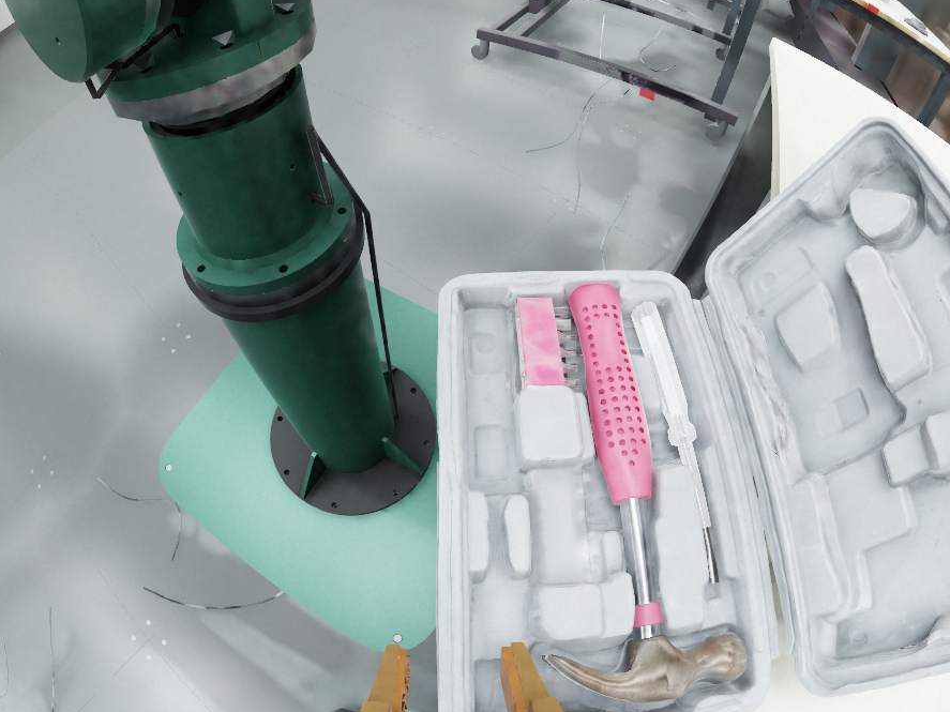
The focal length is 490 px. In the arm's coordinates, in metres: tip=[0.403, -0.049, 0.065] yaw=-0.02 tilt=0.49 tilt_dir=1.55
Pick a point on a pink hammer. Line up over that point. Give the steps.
Pink hammer: pixel (630, 449)
Going straight down, the gripper lands at: (453, 655)
Error right in the image ≈ 0.068 m
Error up in the image ≈ 0.072 m
Image right, in the arm's axes = (cos(yaw), sin(yaw)) = (cos(-0.02), sin(-0.02)) = (1.000, -0.020)
Image up, in the arm's axes = (-sin(yaw), cos(yaw)) = (0.020, 1.000)
Move = error right · image right + error up · image up = 0.068 · (1.000, -0.020) + 0.072 · (0.020, 1.000) = (0.069, 0.071) m
New position = tip + move = (0.403, -0.049) + (0.069, 0.071) = (0.472, 0.022) m
Length of the move = √(0.069² + 0.071²) = 0.099 m
Lined up before moving (within 0.02 m)? 0.099 ≥ 0.02, so no
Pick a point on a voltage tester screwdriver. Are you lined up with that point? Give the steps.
Voltage tester screwdriver: pixel (673, 392)
Going straight down, the gripper lands at: (453, 655)
Error right in the image ≈ 0.093 m
Error up in the image ≈ 0.097 m
Image right, in the arm's axes = (cos(yaw), sin(yaw)) = (cos(-0.02), sin(-0.02)) = (1.000, -0.020)
Image up, in the arm's axes = (-sin(yaw), cos(yaw)) = (0.020, 1.000)
Move = error right · image right + error up · image up = 0.093 · (1.000, -0.020) + 0.097 · (0.020, 1.000) = (0.095, 0.095) m
New position = tip + move = (0.403, -0.049) + (0.095, 0.095) = (0.498, 0.046) m
Length of the move = √(0.095² + 0.095²) = 0.134 m
Lined up (within 0.02 m)? 0.134 ≥ 0.02, so no
